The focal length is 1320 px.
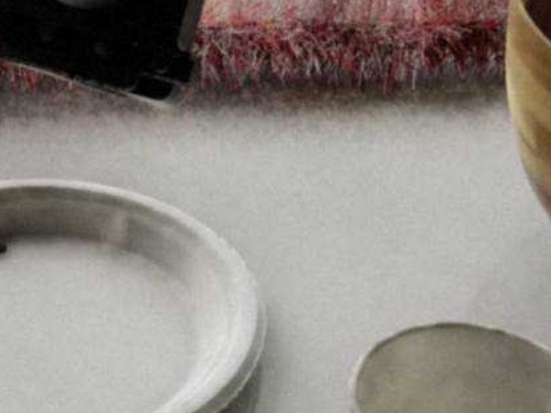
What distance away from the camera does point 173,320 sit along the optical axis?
660mm

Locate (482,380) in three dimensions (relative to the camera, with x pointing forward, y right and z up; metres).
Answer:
(0.496, 0.078, -0.065)

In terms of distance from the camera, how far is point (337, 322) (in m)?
0.672

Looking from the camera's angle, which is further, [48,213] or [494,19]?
[494,19]

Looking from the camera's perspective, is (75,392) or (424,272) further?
(424,272)

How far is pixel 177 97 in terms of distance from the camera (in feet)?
1.514

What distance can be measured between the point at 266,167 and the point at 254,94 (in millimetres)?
92

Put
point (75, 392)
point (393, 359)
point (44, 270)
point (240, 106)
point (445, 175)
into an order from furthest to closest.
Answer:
point (240, 106), point (445, 175), point (44, 270), point (75, 392), point (393, 359)

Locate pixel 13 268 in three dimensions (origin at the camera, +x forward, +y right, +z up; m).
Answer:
(0.685, -0.134, -0.032)

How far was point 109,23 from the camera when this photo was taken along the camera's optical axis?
439 millimetres

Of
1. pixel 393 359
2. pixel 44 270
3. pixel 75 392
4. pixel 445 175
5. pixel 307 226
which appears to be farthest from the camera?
pixel 445 175

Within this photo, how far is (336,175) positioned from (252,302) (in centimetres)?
16.8

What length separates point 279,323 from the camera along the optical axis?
0.668 meters

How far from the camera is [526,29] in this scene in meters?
0.643

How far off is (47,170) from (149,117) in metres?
0.089

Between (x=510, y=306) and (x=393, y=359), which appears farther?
(x=510, y=306)

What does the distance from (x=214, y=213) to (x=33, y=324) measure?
0.459 ft

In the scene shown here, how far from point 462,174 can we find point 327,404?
23.5 cm

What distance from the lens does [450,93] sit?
2.934ft

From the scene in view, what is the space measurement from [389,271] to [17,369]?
20.8 cm

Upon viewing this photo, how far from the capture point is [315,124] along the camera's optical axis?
84.3cm

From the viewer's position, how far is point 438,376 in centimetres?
49.6

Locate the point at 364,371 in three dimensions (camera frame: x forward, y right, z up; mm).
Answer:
(466, 31, -58)
